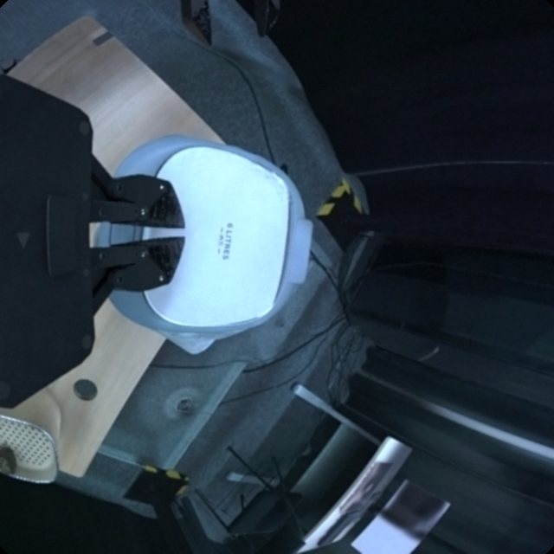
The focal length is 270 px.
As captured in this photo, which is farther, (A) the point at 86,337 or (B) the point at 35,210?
(A) the point at 86,337

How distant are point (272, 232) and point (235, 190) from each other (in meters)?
0.059

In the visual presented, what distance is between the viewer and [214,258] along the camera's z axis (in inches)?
9.34

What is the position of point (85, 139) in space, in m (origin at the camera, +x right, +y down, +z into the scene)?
(-0.059, -0.042, 0.059)

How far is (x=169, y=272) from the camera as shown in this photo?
6.10 inches

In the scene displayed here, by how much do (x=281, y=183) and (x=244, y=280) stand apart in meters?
0.110

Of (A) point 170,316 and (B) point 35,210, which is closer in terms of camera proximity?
(B) point 35,210

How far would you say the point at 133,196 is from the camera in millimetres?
111

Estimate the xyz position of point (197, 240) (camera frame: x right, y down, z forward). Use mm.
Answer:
(-70, -32, 226)

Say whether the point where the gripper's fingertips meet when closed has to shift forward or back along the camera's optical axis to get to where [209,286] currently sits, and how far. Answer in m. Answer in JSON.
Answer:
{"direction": "forward", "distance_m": 0.044}

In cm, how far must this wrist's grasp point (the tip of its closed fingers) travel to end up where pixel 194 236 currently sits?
2.8

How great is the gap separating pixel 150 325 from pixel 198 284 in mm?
59

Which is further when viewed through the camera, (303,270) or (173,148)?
(303,270)

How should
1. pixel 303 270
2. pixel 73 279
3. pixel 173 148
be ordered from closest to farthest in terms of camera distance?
pixel 73 279
pixel 173 148
pixel 303 270

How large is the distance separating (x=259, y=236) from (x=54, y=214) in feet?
0.709

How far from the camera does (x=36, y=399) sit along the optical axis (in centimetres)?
28.7

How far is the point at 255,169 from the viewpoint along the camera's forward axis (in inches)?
9.77

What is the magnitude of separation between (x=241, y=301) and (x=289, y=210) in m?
0.110

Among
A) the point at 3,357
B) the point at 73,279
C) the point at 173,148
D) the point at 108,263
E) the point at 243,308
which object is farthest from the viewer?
the point at 243,308

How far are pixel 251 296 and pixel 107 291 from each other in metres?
0.174

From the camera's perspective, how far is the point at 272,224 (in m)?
0.270

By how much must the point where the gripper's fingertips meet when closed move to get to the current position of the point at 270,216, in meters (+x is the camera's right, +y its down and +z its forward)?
(0.069, -0.027, 0.072)

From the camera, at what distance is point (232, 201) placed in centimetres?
23.9

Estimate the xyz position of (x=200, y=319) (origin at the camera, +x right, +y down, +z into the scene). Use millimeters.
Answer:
(-72, 40, 240)

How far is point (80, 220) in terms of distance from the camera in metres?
0.064

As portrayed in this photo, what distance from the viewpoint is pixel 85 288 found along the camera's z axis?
2.68 inches

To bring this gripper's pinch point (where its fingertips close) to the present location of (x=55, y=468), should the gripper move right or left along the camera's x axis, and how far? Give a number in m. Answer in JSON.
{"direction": "left", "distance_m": 0.292}
